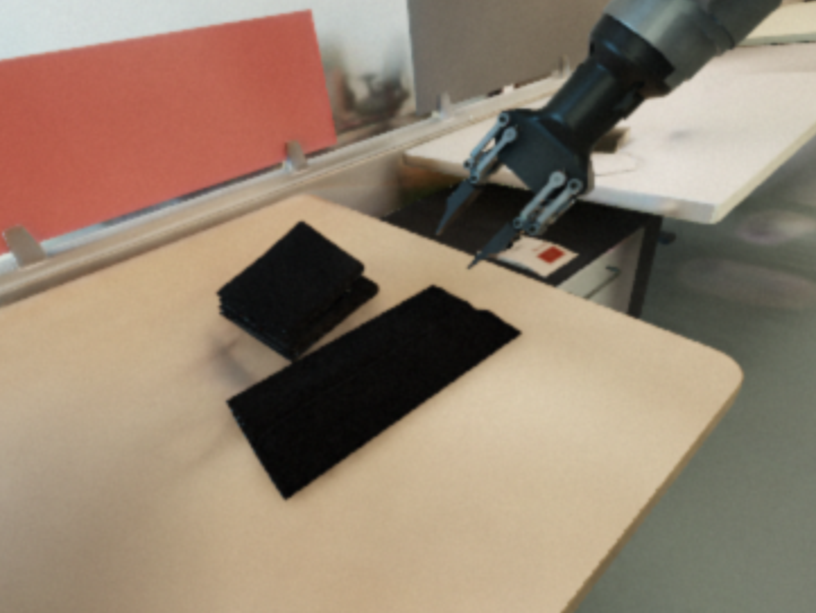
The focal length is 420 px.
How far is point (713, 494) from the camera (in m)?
1.001
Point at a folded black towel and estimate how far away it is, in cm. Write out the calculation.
Position in the image: (281, 304)
Edges: (246, 321), (336, 245)
Apparent size = √((336 - 246)² + (321 - 245)²) = 118 px
True size ≈ 15.8 cm
Distance from the camera = focal length · true size / apparent size = 420 · 15.8 / 118 = 56.2 cm
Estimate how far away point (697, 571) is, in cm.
87.9
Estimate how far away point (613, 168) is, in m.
0.829
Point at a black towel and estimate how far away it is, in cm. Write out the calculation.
Position in the image: (408, 349)
Edges: (253, 452), (467, 302)
Apparent size = √((467 - 253)² + (452 - 302)²) = 261 px
True size ≈ 30.6 cm
Distance from the camera = focal length · true size / apparent size = 420 · 30.6 / 261 = 49.2 cm
